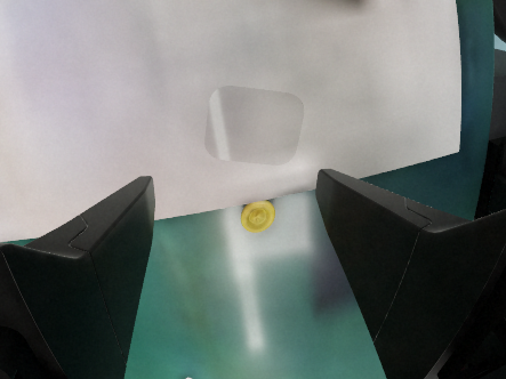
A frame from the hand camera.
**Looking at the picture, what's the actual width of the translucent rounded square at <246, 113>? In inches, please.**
1.7 inches

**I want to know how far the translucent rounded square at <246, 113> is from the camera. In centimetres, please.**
15.1 centimetres

